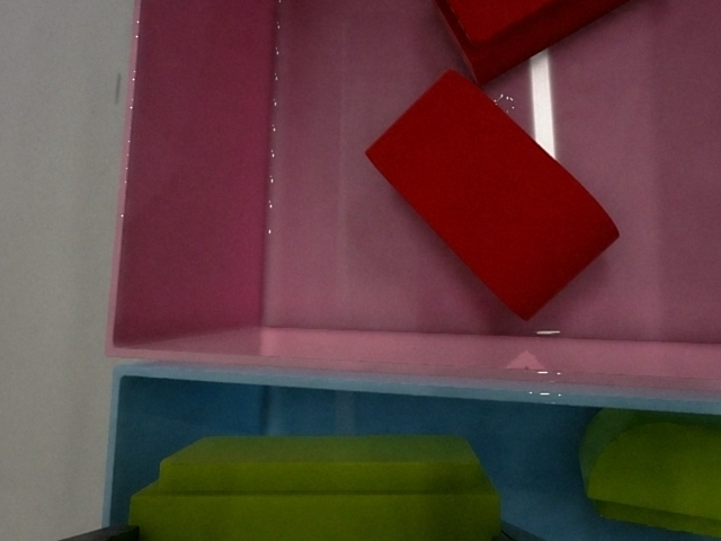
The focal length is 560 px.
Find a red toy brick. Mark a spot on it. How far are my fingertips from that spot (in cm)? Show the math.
Where the fingertips would meet: pixel (327, 508), depth ~ 11.2 cm
Red toy brick: pixel (469, 180), depth ~ 13.4 cm
Forward = object depth - fingertip depth = 13.4 - 11.2 = 2.2 cm
Right of the fingertips ~ 3.1 cm
Down from the fingertips ~ -6.7 cm
Straight-line distance = sqrt(forward**2 + right**2 + down**2) = sqrt(2.2**2 + 3.1**2 + (-6.7)**2) = 7.7 cm
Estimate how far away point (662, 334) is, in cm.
15.8
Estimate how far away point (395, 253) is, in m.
0.18
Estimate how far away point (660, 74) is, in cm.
16.7
